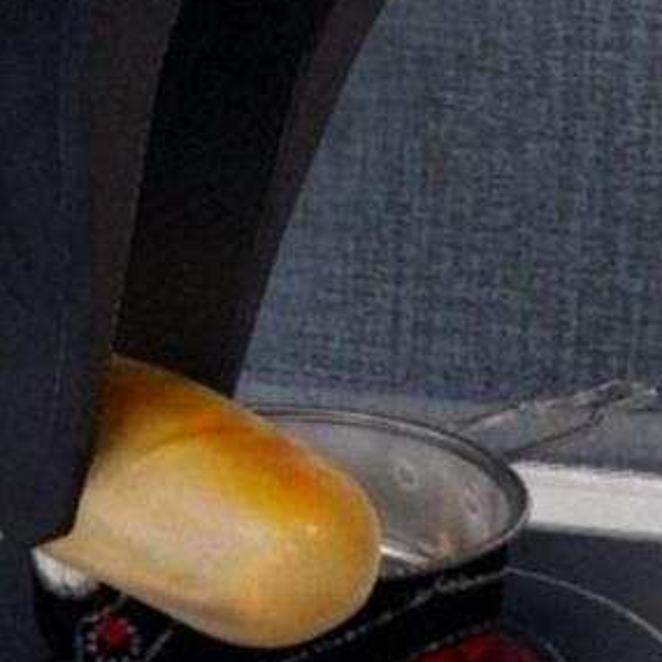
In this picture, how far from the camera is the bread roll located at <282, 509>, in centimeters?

It's roughly 22.1 cm from the lens.

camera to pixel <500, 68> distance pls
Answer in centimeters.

It's 49.7 cm away.

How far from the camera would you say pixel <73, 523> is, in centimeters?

I'd say 23.3 cm.

